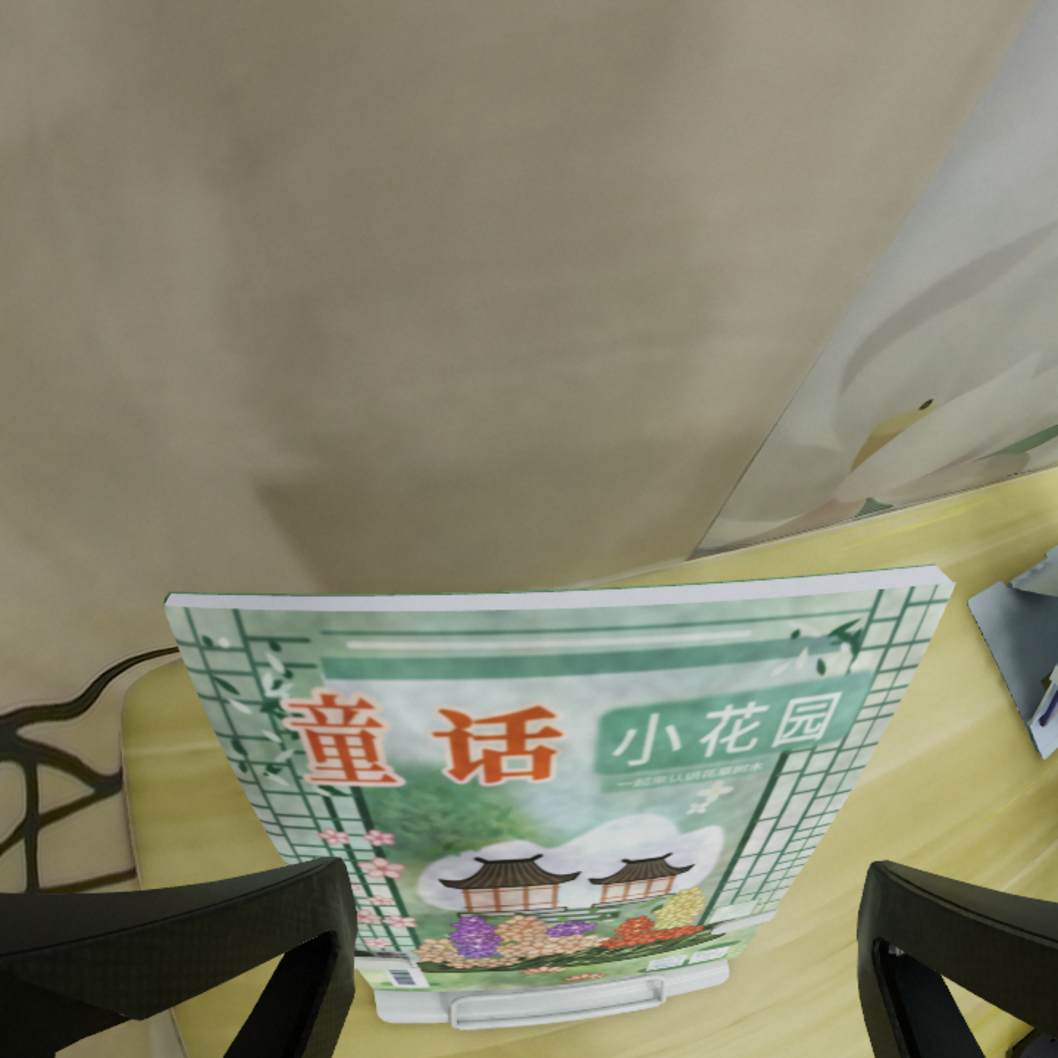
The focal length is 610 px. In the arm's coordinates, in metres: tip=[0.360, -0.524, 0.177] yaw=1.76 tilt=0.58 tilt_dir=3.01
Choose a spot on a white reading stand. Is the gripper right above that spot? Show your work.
White reading stand: at (400, 1007)
Going straight down, the gripper lands at: (532, 862)
Error right in the image ≈ -0.064 m
Error up in the image ≈ -0.106 m
Image right, in the arm's axes = (cos(yaw), sin(yaw)) = (cos(1.76), sin(1.76)) = (-0.188, 0.982)
Image up, in the arm's axes = (-sin(yaw), cos(yaw)) = (-0.982, -0.188)
Move = error right · image right + error up · image up = -0.064 · (-0.188, 0.982) + (-0.106) · (-0.982, -0.188) = (0.116, -0.043) m
New position = tip + move = (0.360, -0.524) + (0.116, -0.043) = (0.476, -0.567) m
Distance to move = √(0.116² + (-0.043)²) = 0.124 m
Lined up (within 0.02 m)? 0.124 ≥ 0.02, so no
